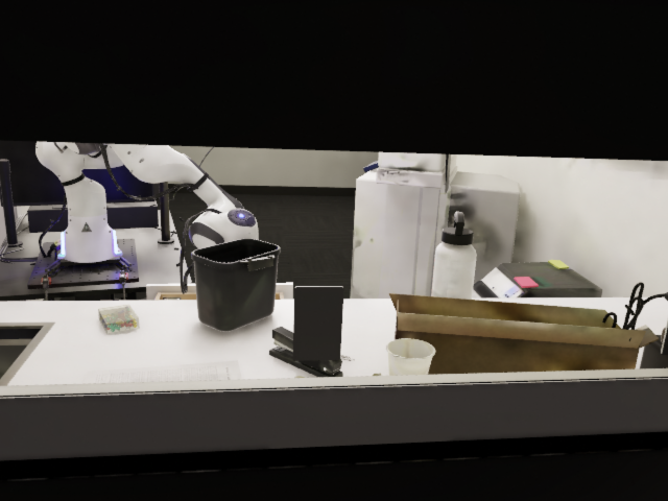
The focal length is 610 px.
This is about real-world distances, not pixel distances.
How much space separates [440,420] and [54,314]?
0.922 metres

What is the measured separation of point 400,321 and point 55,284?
112.6cm

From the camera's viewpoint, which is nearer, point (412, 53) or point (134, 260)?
point (412, 53)

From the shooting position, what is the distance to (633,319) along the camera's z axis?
42.27 inches

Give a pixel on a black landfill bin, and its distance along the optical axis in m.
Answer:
[245,273], 1.322 m

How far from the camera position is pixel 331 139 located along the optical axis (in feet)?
2.676

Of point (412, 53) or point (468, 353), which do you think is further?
point (468, 353)

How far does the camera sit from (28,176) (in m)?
2.302

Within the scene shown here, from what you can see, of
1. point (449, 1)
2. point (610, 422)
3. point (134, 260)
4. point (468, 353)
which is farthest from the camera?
point (134, 260)

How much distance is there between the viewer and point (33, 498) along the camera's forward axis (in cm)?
90.9

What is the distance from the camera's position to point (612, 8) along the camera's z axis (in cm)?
81.6

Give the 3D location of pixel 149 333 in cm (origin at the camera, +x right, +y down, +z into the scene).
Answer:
(-39.9, 18.0, 131.7)

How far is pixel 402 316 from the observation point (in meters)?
1.124

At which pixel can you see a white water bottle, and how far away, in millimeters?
[458, 254], 1304 millimeters

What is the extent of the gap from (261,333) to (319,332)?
0.470 meters

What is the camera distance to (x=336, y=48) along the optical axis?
783 mm

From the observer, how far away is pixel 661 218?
84.23 inches

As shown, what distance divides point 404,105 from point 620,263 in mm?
1885

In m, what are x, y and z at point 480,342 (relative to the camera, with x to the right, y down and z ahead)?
(0.276, 0.174, 1.137)
